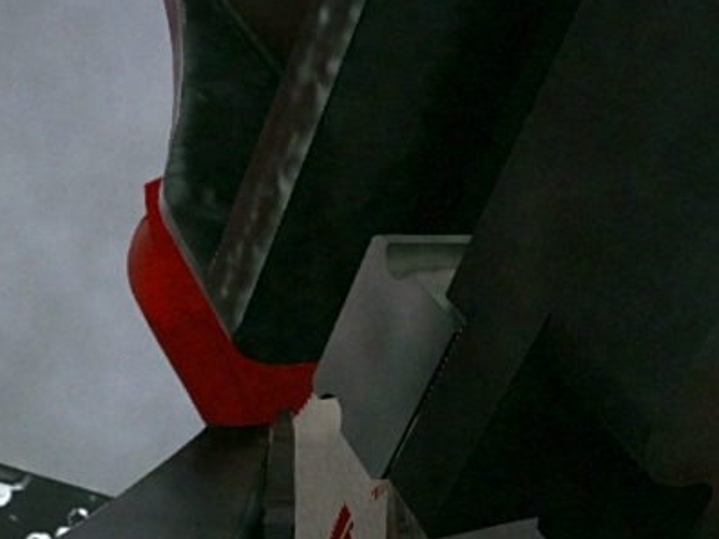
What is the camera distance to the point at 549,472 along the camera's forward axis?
0.04 meters

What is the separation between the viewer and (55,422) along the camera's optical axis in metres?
0.58

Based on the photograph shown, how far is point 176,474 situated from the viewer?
0.10 m

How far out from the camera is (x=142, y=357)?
564 millimetres

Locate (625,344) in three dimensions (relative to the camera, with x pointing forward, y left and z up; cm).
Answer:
(3.3, -0.9, -0.2)

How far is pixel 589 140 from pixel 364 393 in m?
0.02

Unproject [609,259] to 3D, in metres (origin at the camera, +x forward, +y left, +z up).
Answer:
(0.034, -0.008, 0.000)

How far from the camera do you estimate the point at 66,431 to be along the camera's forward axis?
0.58 metres

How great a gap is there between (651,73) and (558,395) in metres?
0.01

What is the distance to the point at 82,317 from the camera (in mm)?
550

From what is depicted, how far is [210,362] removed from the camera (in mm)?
107

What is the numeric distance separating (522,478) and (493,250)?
0.035 ft

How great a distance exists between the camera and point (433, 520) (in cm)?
4.1

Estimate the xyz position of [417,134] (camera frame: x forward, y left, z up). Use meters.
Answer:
(0.054, -0.003, 0.007)

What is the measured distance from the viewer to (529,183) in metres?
0.04

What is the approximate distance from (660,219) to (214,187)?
0.04 m
